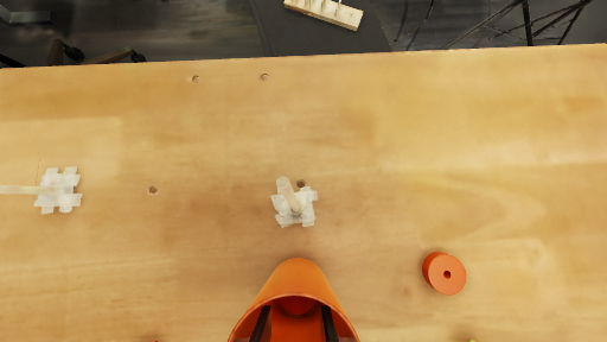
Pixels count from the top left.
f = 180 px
lateral and vertical end effector move to the wooden peg near <302, 207> ... right 0 centimeters, then up 8 centimeters
forward distance from the fingertips along the gripper's axis to the wooden peg near <302, 207> ... 5 centimeters
